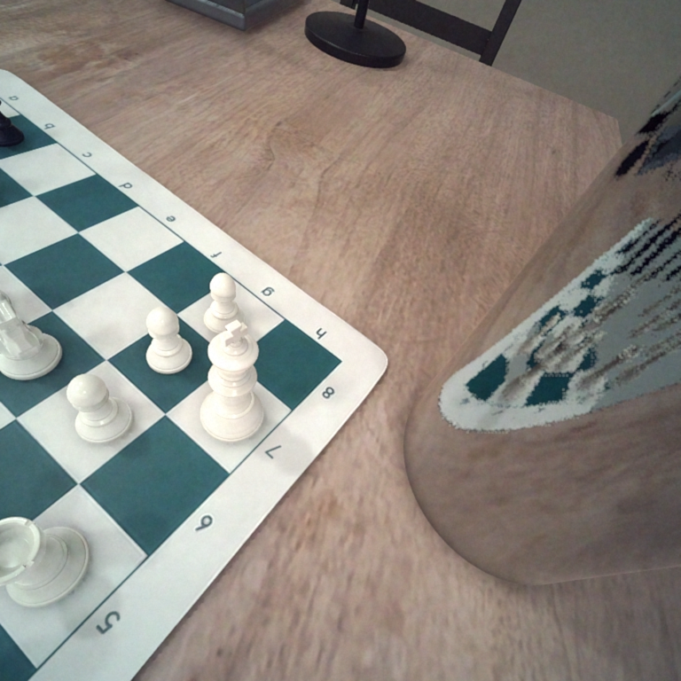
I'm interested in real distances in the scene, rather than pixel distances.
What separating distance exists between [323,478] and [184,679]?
0.257 feet

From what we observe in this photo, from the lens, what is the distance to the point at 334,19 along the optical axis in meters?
0.462

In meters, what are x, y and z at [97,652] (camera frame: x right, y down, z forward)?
(-0.075, 0.096, 0.125)

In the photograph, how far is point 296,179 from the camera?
29.5cm

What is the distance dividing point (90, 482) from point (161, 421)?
33 millimetres

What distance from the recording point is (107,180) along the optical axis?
247mm

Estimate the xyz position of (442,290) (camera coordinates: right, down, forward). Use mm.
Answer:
(65, -32, 260)

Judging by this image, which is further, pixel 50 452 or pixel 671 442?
pixel 50 452

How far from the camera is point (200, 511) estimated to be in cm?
15.3

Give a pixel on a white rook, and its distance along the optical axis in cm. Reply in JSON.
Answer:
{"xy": [34, 554], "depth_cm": 10.8}

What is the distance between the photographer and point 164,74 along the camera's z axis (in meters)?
0.341

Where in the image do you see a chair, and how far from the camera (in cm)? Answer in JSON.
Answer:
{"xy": [480, 38], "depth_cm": 97.8}

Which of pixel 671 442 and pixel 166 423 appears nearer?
pixel 671 442

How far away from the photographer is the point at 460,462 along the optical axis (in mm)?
141

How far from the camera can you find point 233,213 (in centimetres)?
25.9

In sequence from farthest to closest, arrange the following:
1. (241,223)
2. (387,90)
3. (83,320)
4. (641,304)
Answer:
(387,90) > (241,223) > (83,320) > (641,304)

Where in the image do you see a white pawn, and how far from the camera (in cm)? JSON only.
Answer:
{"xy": [94, 403], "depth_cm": 14.2}

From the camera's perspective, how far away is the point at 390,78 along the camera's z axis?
441 millimetres

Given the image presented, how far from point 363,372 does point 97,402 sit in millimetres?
116

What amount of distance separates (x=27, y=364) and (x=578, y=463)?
19.8 centimetres
